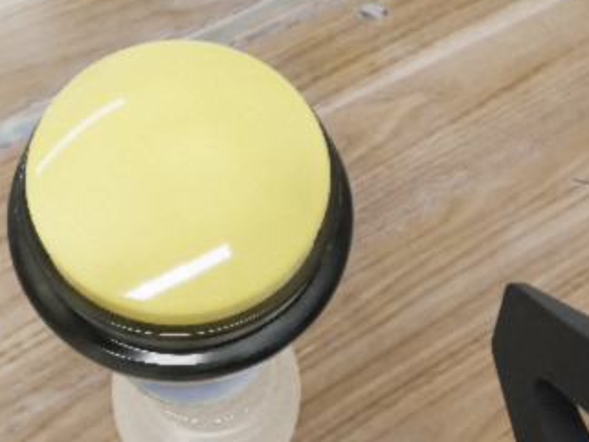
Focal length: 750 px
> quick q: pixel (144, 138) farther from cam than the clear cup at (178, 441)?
No
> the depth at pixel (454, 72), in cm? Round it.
Looks like 48 centimetres.
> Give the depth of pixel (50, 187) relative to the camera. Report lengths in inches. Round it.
6 inches, roughly.
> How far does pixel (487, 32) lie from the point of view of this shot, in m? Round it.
Close to 0.49 metres.
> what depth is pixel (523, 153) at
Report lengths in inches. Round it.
I'd estimate 18 inches.
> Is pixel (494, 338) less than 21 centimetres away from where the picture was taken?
Yes
